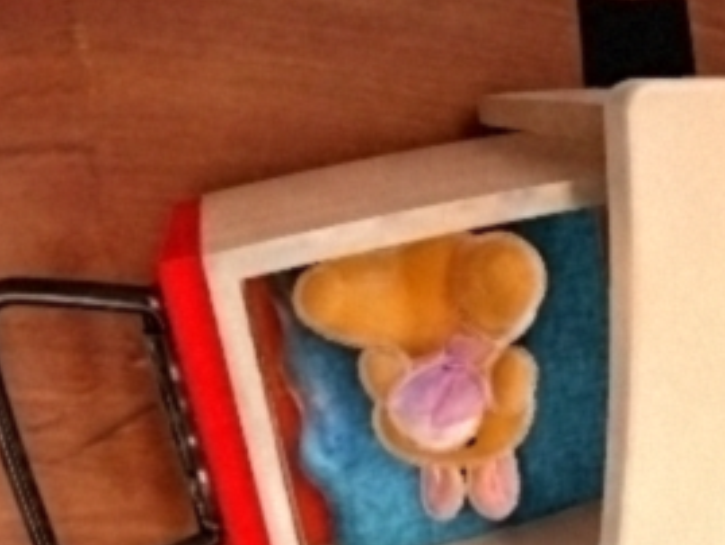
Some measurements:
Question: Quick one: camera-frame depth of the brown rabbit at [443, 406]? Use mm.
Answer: approx. 153 mm

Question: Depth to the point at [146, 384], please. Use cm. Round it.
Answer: approx. 23 cm

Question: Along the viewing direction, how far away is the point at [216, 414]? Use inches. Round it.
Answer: approx. 6 in

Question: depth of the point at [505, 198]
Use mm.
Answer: approx. 149 mm

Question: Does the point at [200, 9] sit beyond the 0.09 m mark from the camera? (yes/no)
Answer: yes

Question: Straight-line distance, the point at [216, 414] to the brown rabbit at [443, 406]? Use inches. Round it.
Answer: approx. 2 in

